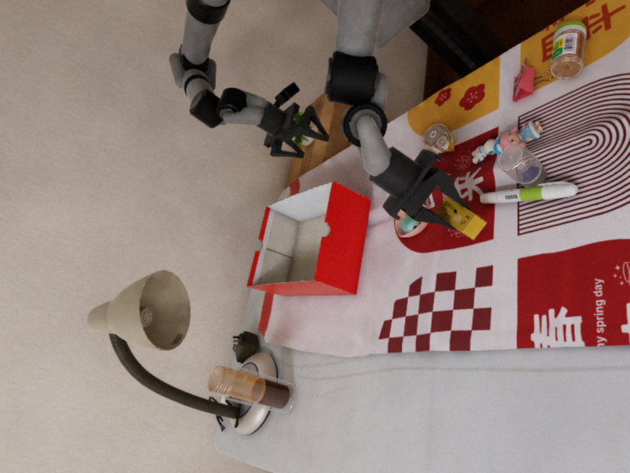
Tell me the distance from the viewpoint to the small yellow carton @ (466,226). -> Somewhere near 0.606 m.
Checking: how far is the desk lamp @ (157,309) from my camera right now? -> It's roughly 0.824 m from the lens.
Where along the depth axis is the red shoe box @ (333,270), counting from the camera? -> About 0.819 m.
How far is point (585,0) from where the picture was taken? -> 1.699 m.
